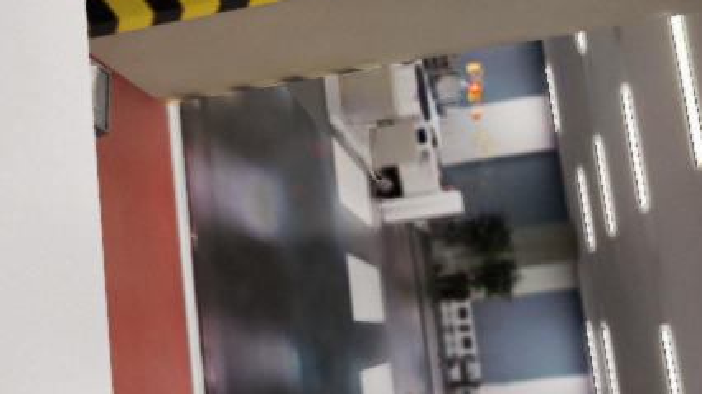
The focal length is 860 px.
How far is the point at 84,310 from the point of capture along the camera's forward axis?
0.567 meters

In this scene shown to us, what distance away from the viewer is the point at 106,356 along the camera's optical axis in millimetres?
587

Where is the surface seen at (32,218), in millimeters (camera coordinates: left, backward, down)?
(195, -519, 13)

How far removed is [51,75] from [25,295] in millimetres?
156

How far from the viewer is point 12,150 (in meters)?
0.508

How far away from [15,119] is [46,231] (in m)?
0.072

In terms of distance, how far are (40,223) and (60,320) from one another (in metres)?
0.062

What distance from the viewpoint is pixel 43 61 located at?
0.562 metres

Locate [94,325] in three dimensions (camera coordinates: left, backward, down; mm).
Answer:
(174, -577, 87)

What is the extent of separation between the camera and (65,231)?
0.556 metres

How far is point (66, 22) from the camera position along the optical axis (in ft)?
1.978

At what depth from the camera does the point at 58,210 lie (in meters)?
0.552

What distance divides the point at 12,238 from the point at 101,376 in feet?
0.426

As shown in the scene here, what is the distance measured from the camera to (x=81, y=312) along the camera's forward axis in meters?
0.562

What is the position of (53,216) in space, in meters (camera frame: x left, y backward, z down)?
(0.190, -0.545, 0.013)

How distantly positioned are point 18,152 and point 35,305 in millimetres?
93

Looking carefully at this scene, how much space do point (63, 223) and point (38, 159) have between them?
0.046m

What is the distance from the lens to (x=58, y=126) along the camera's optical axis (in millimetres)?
569
